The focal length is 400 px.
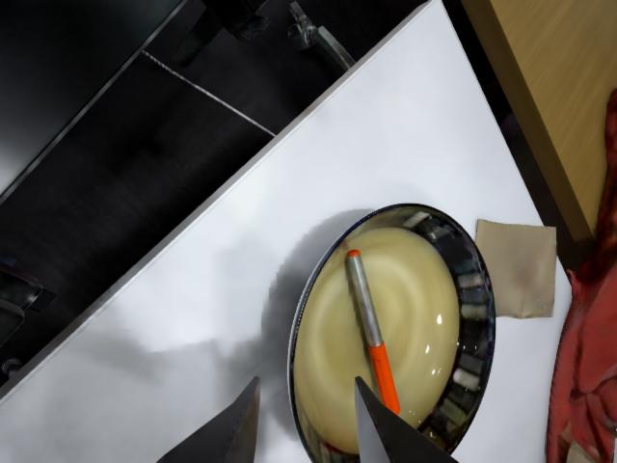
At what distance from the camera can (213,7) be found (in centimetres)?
25.5

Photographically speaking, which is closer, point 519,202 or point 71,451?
point 71,451

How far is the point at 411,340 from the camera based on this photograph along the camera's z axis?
0.345m

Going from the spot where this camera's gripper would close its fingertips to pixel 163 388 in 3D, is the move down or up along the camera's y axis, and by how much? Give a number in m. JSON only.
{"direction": "down", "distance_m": 0.024}

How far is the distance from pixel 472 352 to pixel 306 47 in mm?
977

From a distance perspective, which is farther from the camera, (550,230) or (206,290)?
(550,230)

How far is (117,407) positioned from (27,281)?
9.7cm

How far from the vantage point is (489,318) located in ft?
1.104

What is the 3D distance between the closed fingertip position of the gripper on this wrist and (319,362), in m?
0.109

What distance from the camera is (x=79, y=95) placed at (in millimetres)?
150

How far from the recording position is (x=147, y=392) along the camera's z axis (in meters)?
0.243

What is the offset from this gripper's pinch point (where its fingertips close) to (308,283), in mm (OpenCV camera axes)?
(1, -43, 50)

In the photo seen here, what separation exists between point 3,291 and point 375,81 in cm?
29.2

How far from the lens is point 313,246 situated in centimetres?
30.7

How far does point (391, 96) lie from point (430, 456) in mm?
294

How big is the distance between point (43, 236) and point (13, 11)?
808 mm

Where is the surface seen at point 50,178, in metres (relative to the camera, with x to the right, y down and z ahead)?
(-0.525, -0.107, 0.818)

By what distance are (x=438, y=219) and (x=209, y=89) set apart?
846 millimetres

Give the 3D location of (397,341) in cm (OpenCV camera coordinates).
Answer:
(7.5, 9.2, 33.6)

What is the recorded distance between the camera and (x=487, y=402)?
43.8 centimetres

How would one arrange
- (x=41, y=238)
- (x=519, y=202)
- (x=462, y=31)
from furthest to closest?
(x=462, y=31)
(x=41, y=238)
(x=519, y=202)

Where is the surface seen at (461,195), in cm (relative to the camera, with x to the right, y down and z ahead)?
(15.4, -3.6, 40.4)

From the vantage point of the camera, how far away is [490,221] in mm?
429

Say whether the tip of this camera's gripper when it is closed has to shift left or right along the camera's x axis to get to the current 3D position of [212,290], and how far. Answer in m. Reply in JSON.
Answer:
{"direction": "left", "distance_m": 0.062}

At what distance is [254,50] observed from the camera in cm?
105.8

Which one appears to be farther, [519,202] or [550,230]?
[550,230]

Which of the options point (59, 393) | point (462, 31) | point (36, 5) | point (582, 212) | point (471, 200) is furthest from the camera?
point (462, 31)
